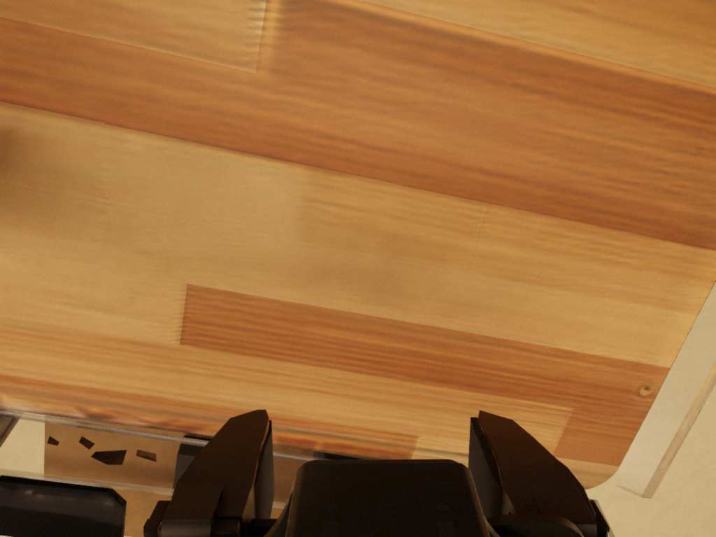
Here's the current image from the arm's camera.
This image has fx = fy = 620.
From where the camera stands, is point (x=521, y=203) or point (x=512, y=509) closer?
Point (x=512, y=509).
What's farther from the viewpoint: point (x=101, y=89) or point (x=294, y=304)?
Point (x=294, y=304).
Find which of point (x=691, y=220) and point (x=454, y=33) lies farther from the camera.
Point (x=691, y=220).
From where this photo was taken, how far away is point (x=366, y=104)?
23.0 centimetres.
